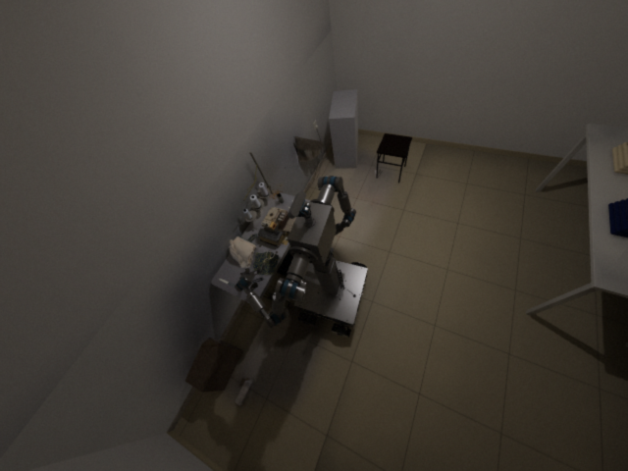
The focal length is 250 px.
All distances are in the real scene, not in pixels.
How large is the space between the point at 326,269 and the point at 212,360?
53.31 inches

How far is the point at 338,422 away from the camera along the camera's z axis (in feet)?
6.986

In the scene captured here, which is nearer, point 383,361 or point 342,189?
point 342,189

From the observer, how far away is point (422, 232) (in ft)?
9.424

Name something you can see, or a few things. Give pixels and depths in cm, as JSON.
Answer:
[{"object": "black stool", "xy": [396, 145], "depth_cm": 296.7}, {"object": "cream overlock machine", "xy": [270, 225], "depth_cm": 210.2}, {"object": "brown box", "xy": [214, 369], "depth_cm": 214.8}, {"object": "folded cream garment", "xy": [246, 250], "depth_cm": 216.7}]

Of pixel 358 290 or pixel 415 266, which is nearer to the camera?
pixel 358 290

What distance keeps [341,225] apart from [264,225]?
0.680 m

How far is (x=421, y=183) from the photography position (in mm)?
3209

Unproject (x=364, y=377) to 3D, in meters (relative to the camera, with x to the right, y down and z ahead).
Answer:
(0.461, 1.293, 2.260)

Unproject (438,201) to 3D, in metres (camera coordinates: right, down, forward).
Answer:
(1.521, -0.415, 3.037)

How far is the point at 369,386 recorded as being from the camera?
2.220 meters

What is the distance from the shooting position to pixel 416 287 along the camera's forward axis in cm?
257.7

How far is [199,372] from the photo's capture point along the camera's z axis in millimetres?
2153

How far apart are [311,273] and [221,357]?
1.104m

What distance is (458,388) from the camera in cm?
210.5

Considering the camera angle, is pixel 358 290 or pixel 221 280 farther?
pixel 358 290

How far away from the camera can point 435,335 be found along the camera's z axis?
7.646 feet

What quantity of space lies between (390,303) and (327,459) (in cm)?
141.3
